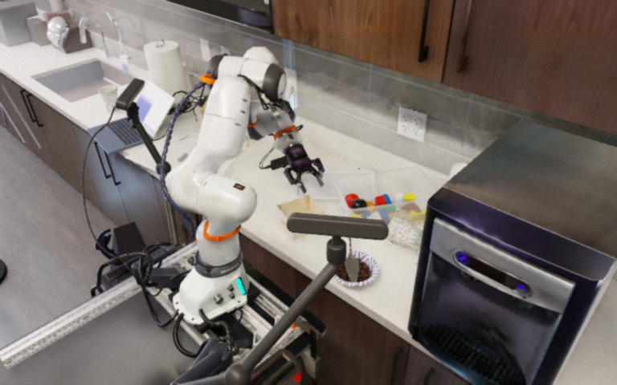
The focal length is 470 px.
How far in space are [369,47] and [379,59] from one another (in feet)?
0.14

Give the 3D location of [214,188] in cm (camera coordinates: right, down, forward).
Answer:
(-22.4, -0.9, 113.3)

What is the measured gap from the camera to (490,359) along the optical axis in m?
1.18

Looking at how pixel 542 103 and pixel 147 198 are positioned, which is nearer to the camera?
pixel 542 103

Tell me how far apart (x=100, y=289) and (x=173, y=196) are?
1.56 metres

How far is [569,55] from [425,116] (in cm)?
72.8

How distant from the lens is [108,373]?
121.9 cm

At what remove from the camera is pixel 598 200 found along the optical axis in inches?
40.63

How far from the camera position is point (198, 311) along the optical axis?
1275 millimetres

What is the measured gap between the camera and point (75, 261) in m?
2.81

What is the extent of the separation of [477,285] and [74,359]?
1.06 meters

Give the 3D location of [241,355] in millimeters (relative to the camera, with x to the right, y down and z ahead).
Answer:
(-172, 420, 1212)

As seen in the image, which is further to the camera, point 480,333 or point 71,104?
point 71,104

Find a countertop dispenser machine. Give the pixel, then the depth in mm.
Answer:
(513, 208), 1017 mm

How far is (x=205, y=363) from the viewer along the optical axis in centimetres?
110.2

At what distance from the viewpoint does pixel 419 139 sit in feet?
5.66

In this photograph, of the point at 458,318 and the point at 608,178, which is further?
the point at 458,318

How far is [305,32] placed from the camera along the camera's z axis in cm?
141.1
